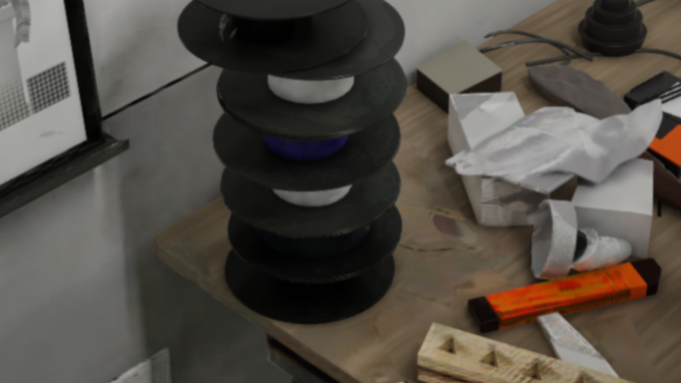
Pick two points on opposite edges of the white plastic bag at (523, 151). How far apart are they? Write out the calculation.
Real size ~ 24.7 cm
Edges: (451, 157), (651, 143)
Size in the image = sqrt((651 - 451)**2 + (157 - 143)**2) = 200 px
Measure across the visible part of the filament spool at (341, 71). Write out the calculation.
Real size ~ 18.7 cm
Edges: (248, 124), (404, 37)
Size in the image = sqrt((404 - 248)**2 + (124 - 37)**2) = 179 px
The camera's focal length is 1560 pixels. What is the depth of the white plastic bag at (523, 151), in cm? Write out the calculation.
Distance from the camera = focal length * real size / size in the image = 1560 * 24.7 / 200 = 192.7 cm
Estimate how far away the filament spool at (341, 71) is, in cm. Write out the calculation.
Distance from the camera = focal length * real size / size in the image = 1560 * 18.7 / 179 = 163.0 cm
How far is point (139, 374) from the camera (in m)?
2.004
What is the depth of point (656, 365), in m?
1.711
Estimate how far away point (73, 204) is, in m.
1.800
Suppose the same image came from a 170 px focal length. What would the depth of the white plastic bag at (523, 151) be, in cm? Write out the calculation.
Distance from the camera = focal length * real size / size in the image = 170 * 24.7 / 200 = 21.0 cm
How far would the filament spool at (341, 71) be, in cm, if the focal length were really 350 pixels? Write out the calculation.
Distance from the camera = focal length * real size / size in the image = 350 * 18.7 / 179 = 36.6 cm
